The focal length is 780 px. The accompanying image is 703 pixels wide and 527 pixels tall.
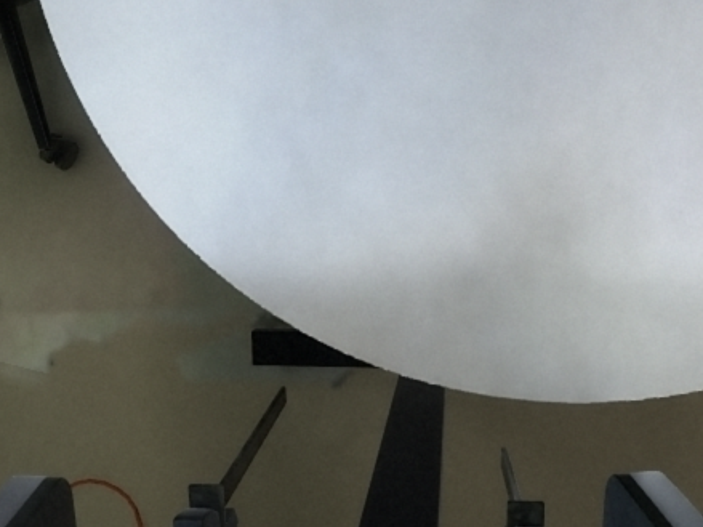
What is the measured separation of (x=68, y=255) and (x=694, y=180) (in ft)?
3.83

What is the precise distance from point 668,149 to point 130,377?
3.721 ft

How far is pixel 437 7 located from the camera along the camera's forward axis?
2.062ft

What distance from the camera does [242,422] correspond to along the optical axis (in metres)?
1.47

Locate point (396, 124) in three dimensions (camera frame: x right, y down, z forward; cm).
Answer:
(3.7, -11.5, 64.5)

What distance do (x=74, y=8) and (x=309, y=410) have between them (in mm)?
932

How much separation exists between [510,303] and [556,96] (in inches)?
6.75

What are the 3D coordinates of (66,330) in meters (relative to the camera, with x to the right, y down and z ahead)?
(-0.539, 0.127, 1.488)

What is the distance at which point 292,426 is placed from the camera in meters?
1.46

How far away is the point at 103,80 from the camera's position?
67.3 cm

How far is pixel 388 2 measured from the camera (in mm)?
633

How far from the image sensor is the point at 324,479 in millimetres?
1460

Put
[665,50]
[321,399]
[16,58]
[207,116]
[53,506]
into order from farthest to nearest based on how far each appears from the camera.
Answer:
[321,399], [16,58], [207,116], [665,50], [53,506]

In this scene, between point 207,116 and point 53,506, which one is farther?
point 207,116

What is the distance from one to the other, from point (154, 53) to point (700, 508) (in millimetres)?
1220

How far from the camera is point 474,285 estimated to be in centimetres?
65.4

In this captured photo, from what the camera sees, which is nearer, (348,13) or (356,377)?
(348,13)

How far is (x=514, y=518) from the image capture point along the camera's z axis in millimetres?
474

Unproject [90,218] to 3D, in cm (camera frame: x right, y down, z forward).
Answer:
(-48.2, -8.3, 145.3)

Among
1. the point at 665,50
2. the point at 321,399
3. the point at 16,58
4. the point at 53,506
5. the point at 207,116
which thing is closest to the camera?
the point at 53,506

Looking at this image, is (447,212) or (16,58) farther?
(16,58)

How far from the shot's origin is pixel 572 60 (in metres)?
0.62

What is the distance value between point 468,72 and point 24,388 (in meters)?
1.21
